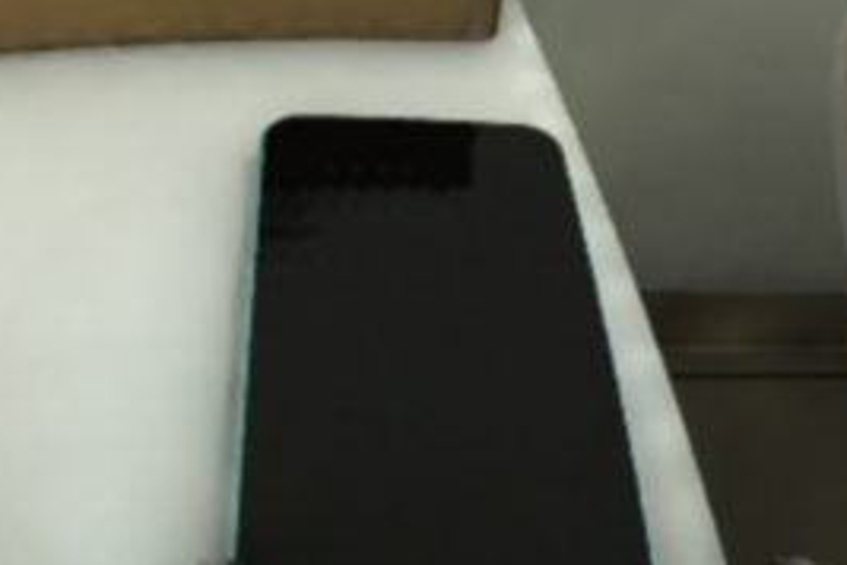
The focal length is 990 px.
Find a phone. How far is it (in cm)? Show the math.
Pixel: (512, 487)
Opposite edges: (237, 417), (628, 417)
Size in the image = 628 − 237 = 391 px
Real size ≈ 7.0 cm
Depth = focal length × real size / size in the image = 990 × 7.0 / 391 = 17.7 cm
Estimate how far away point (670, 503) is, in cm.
17.4
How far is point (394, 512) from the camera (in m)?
0.159
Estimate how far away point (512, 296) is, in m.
0.187
